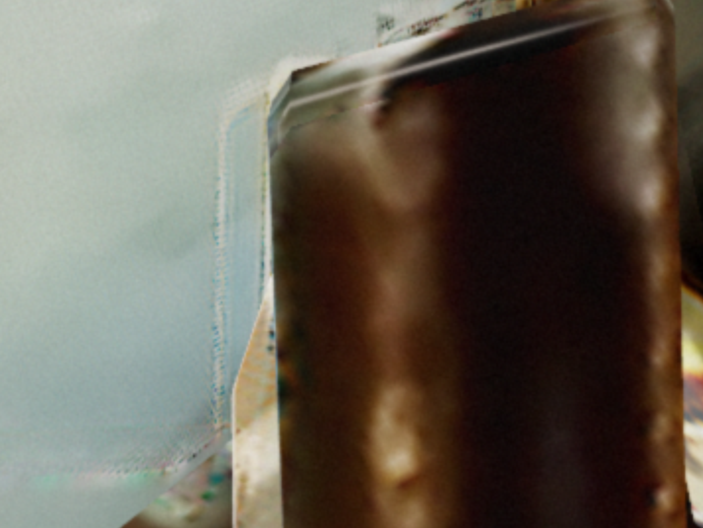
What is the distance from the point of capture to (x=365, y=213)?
142 mm

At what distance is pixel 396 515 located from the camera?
14.3cm

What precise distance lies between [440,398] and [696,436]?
97mm

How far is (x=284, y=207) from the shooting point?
138 millimetres

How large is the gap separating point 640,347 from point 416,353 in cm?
3.1

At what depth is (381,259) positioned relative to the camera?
0.143 meters

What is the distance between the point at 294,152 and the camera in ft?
0.454

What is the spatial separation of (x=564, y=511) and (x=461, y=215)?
0.037 metres

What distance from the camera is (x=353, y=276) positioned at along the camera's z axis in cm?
14.1

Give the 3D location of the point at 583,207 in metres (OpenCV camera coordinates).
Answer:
(0.028, -0.007, 0.155)

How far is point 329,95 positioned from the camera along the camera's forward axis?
5.57 inches

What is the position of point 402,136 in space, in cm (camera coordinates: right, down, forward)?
(0.6, -1.5, 14.4)

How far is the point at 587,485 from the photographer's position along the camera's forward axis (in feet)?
0.505

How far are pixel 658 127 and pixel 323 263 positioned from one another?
49mm
